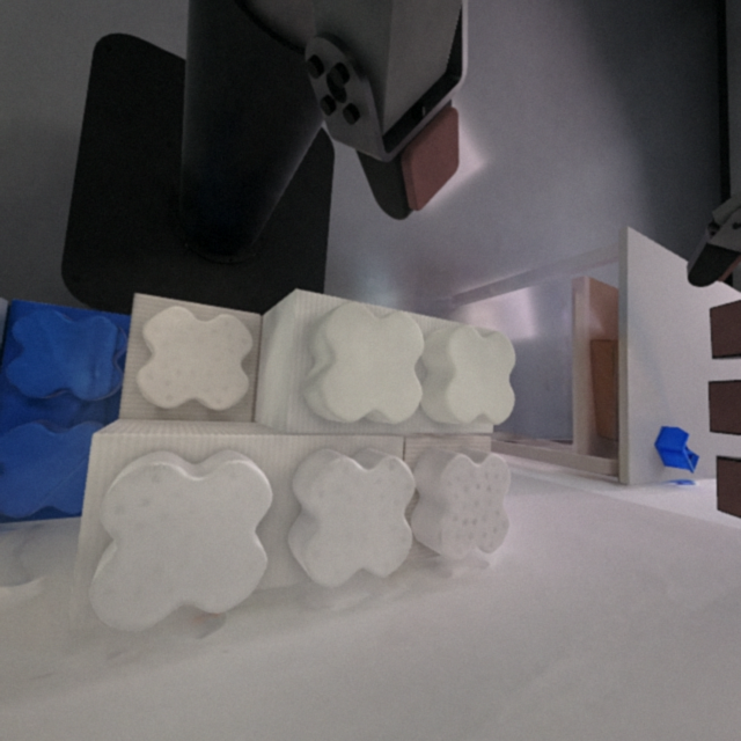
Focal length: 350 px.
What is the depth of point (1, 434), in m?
0.47
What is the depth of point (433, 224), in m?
1.66
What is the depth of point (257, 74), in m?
0.34
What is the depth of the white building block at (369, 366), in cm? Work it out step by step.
Actual span: about 31.7 cm
Edge pixels: (260, 358), (509, 378)
Span in pixels = sqrt((509 - 260)^2 + (378 - 358)^2) = 250 px
Depth = focal length * actual span / span in pixels = 350 * 31.7 / 250 = 44.4 cm
